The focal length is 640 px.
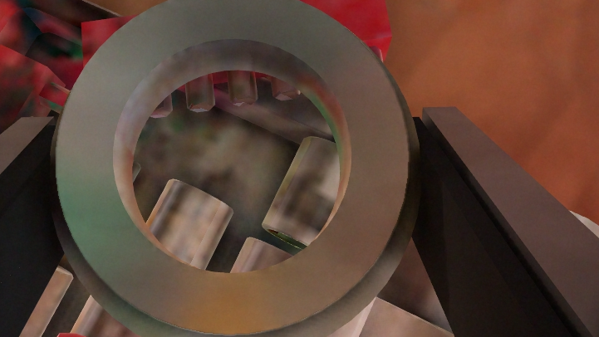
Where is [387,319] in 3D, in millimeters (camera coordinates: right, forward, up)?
(19, 142, -33)

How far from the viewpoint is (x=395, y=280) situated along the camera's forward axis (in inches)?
6.00

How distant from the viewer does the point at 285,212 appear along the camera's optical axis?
0.133 meters

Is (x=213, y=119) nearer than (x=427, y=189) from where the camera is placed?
No

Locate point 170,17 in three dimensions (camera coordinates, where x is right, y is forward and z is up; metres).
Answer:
(-0.013, 0.064, 0.015)

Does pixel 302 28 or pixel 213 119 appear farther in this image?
pixel 213 119

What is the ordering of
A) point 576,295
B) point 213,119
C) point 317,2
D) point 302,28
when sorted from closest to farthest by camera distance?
point 576,295 < point 302,28 < point 317,2 < point 213,119

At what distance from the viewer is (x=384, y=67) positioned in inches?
2.86

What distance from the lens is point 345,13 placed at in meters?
0.133

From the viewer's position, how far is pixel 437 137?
74 mm

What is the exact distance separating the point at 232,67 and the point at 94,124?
0.059ft

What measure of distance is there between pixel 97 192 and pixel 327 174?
78 mm

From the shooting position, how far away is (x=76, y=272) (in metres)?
0.067

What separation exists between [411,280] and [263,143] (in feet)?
0.154

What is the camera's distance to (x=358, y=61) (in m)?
0.064

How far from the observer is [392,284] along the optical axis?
0.499 ft

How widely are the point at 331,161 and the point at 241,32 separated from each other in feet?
0.241

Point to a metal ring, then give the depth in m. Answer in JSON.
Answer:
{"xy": [340, 251], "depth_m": 0.061}
